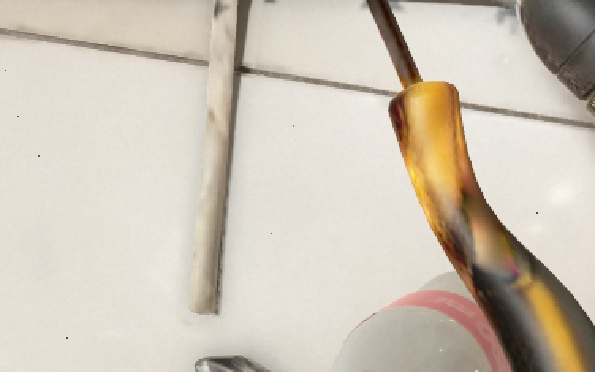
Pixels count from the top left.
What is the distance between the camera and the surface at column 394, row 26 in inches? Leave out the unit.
8
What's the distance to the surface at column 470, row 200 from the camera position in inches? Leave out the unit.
7
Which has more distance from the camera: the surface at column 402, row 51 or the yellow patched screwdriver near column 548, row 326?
surface at column 402, row 51
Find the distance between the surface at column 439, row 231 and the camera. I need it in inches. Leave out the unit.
7
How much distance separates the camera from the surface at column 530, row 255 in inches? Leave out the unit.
7
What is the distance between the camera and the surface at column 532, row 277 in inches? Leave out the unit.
7
